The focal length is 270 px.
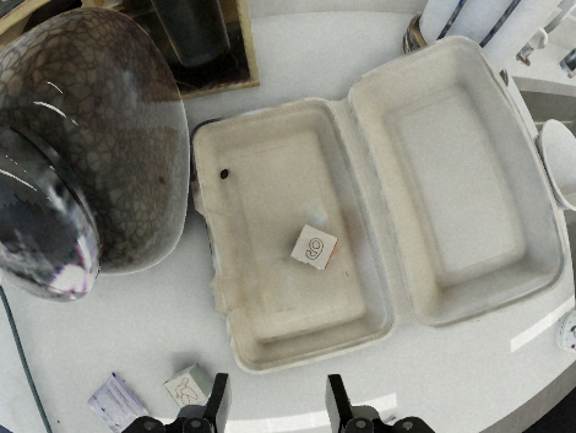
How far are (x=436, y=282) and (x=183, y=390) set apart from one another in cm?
25.7

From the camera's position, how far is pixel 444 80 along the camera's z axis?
0.230m

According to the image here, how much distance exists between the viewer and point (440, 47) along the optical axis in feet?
0.657

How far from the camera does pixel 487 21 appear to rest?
0.567 feet

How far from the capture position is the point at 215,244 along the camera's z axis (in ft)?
0.749

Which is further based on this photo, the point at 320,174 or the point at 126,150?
the point at 320,174

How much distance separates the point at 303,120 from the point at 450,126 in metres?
0.154

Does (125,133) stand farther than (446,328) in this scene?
No

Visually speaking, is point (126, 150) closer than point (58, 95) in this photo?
No

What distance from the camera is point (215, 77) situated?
27.6cm

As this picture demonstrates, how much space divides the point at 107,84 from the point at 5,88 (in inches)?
2.38

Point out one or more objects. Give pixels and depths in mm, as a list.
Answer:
- takeaway food container (438, 123): 241 mm
- small cube block (315, 241): 225 mm

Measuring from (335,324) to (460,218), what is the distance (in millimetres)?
155

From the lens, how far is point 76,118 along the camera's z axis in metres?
0.096

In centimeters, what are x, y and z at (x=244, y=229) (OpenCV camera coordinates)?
(-4.1, 1.3, 25.6)

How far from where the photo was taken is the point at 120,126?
12.9 cm

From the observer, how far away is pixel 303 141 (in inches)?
10.74

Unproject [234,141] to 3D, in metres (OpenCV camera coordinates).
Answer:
(-0.054, -0.076, 0.268)
